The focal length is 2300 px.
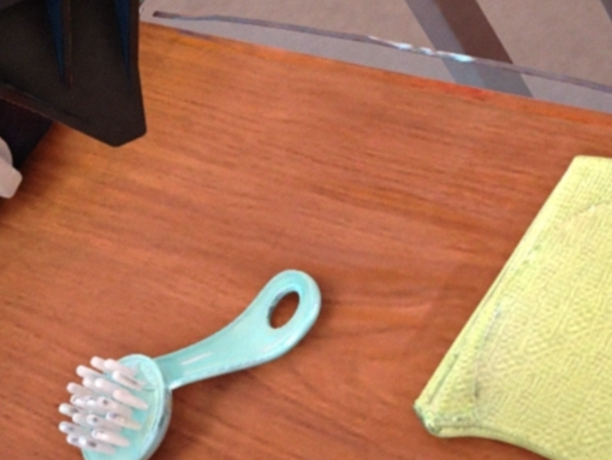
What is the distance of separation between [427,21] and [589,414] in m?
0.60

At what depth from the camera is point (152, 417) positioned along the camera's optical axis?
74.8 cm

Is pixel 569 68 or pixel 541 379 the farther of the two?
pixel 569 68

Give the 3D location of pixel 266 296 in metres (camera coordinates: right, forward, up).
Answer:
(-0.013, 0.777, -0.023)

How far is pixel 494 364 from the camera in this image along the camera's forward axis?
707mm

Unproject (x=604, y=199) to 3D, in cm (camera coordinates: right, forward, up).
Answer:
(9.5, 72.8, 1.0)

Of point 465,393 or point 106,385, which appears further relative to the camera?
point 106,385

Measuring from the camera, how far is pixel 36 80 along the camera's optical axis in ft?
2.28

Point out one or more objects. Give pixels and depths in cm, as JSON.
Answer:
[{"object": "turquoise scrub brush", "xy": [135, 430], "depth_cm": 75.1}]

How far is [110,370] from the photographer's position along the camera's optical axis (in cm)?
75.3

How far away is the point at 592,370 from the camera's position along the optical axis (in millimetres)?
688

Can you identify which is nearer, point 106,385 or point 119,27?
point 119,27

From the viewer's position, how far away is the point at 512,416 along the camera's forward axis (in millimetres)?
691

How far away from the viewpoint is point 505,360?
0.71 m

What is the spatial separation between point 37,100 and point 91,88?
0.02 m

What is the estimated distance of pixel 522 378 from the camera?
27.49 inches

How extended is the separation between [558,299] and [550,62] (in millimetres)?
1172

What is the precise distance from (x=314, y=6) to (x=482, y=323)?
135.2cm
